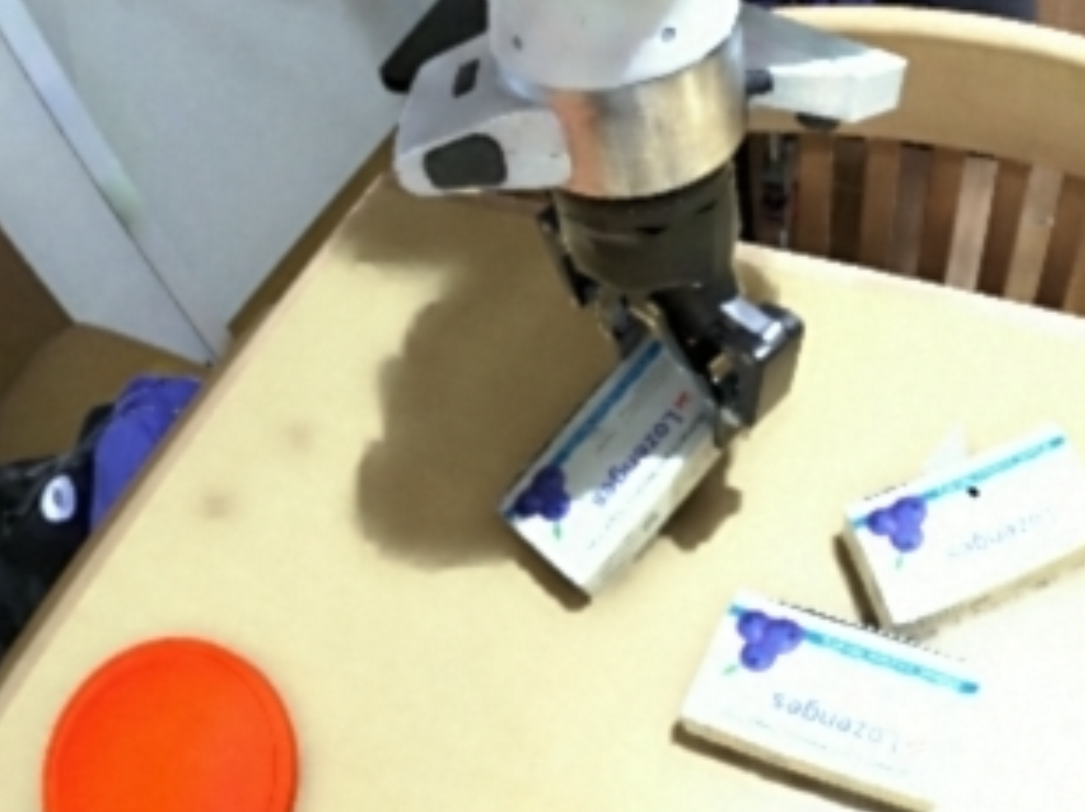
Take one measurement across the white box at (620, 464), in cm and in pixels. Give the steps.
Actual size ≈ 7.1 cm
Endpoints: (567, 417), (672, 510)
Size in the image = √((672 − 567)² + (510 − 417)²) = 140 px
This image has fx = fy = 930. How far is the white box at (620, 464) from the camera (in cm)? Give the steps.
Depth = focal length × actual size / size in the image = 930 × 7.1 / 140 = 47.2 cm
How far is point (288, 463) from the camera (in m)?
0.541
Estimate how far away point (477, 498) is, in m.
0.497
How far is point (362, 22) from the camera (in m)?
1.904
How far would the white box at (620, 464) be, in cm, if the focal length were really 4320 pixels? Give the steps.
Depth = focal length × actual size / size in the image = 4320 × 7.1 / 140 = 219.1 cm
